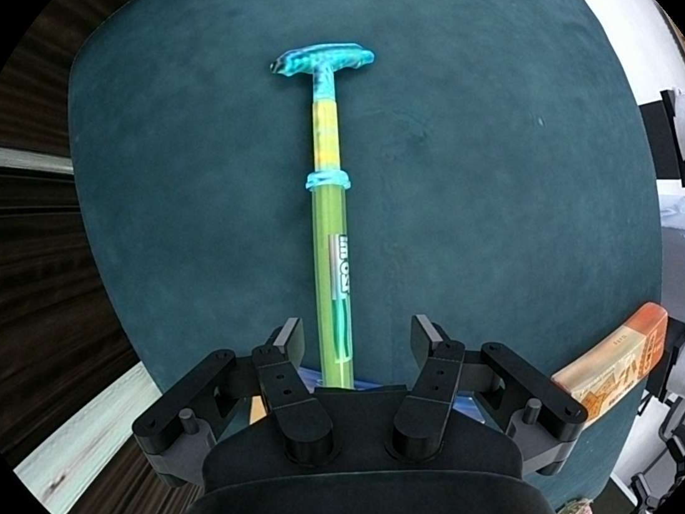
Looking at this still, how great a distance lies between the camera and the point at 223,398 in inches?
3.99

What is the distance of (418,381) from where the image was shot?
0.075 meters

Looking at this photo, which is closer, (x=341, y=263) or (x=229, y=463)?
(x=229, y=463)

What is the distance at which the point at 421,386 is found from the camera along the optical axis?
7.3 centimetres

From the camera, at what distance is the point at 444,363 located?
84mm

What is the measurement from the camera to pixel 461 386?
0.101m

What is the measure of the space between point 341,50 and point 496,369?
8.90 inches

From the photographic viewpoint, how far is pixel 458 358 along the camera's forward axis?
9.5cm

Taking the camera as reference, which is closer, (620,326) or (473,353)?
(473,353)

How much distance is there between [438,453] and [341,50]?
0.238 meters

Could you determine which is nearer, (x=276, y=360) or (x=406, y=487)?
(x=406, y=487)

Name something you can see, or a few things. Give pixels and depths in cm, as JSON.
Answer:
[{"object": "cracker box", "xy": [585, 383], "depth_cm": 19.8}]

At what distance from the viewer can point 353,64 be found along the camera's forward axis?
7.07 inches

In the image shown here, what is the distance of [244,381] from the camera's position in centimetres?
10.2

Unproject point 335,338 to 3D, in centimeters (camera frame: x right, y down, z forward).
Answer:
(-0.5, 5.2, 17.3)

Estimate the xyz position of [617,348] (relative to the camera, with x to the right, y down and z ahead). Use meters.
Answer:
(0.336, 0.109, 0.204)

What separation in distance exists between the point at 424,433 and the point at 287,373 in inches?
1.91
